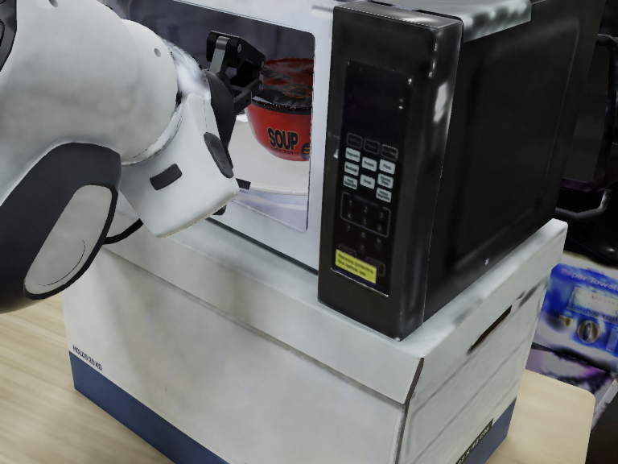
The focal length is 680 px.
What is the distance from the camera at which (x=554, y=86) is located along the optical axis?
601 mm

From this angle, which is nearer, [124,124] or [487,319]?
[124,124]

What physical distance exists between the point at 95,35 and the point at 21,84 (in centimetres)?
5.0

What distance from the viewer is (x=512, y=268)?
2.166 feet

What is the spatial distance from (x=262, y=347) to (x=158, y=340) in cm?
16.0

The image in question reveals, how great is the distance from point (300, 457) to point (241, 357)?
0.114 meters

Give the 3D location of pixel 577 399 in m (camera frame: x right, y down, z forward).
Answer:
(0.384, 0.239, 0.977)

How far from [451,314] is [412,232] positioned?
0.402ft

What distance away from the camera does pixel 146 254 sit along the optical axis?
0.704 meters

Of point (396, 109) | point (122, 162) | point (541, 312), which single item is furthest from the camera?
point (541, 312)

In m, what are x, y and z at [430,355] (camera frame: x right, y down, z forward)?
(0.095, 0.097, 0.535)

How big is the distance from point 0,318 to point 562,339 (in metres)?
1.159

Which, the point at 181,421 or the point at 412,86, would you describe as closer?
the point at 412,86

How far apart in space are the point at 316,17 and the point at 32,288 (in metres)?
0.289

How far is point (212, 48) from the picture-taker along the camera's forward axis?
0.531 m

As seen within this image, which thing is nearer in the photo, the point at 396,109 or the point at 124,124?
the point at 124,124

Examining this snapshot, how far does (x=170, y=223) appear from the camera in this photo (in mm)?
435

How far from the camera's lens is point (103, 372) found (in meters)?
0.860

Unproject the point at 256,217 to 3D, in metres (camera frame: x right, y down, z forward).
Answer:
(-0.050, -0.014, 0.647)

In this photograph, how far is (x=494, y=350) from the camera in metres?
0.717

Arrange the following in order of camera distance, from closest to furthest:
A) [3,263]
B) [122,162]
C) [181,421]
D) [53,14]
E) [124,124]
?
1. [53,14]
2. [3,263]
3. [124,124]
4. [122,162]
5. [181,421]

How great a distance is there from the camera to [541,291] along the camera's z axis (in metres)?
0.791

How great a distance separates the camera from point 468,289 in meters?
0.620
